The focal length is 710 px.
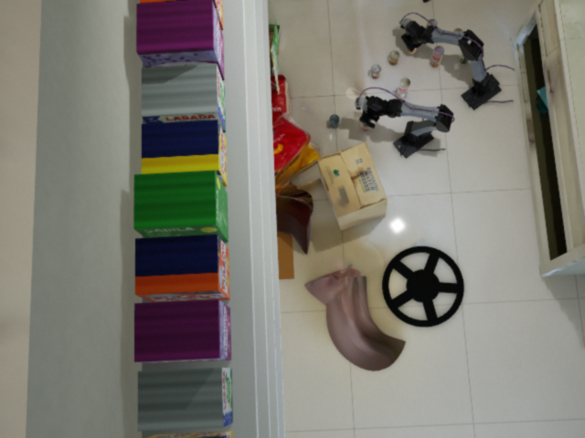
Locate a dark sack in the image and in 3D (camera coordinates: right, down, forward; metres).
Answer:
(298, 219), at (0.029, 0.002, 3.484)

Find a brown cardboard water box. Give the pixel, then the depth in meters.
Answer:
[339,172], 3.385 meters

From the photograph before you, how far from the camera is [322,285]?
361.1cm

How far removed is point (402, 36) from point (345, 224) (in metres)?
1.06

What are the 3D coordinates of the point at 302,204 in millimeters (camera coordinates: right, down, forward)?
(47, -70, 3495)

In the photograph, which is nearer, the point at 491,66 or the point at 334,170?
the point at 334,170

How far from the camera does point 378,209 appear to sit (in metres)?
3.51

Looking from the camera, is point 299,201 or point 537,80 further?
point 537,80

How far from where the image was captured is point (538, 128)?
3.69 meters

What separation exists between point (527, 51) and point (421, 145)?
0.76 metres

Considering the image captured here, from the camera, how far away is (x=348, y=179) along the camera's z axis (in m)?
3.37

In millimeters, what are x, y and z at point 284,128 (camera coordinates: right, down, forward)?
(-40, -463, 3604)

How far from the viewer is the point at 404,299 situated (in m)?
3.59

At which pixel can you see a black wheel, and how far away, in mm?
(417, 287), 3591 mm

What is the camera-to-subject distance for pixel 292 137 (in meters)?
3.55

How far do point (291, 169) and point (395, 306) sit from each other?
0.88 m

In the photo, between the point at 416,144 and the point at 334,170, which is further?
the point at 416,144

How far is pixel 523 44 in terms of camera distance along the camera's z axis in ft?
12.46

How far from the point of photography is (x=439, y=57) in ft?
12.34

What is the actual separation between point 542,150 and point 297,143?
1278mm
